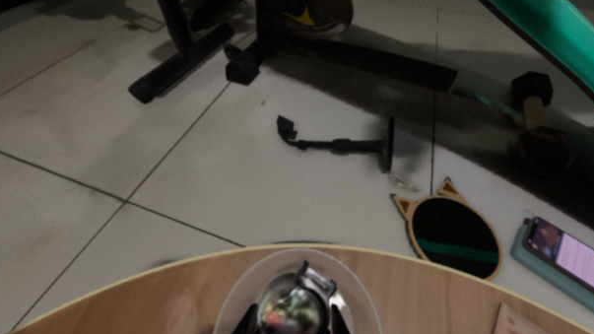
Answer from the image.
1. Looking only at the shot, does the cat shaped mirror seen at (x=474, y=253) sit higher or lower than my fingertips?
higher
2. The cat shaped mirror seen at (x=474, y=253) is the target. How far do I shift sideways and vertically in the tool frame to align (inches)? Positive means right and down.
[11.6, 6.7]
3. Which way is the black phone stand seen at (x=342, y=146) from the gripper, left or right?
right
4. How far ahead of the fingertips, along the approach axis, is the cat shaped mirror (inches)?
10.6
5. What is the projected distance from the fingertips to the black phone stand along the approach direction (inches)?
16.2
